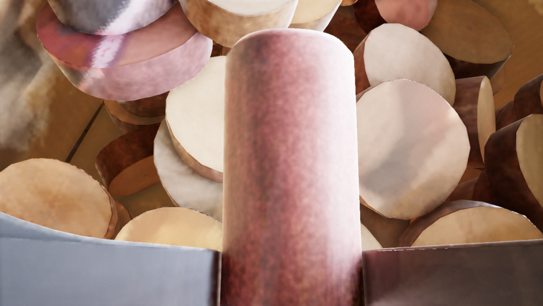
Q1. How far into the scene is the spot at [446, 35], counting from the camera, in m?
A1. 0.229 meters

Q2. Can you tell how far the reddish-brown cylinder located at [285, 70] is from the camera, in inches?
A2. 3.0 inches

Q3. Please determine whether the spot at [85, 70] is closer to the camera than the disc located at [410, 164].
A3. yes

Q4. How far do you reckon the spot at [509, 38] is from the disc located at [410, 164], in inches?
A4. 5.6 inches

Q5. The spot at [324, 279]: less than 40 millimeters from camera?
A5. no

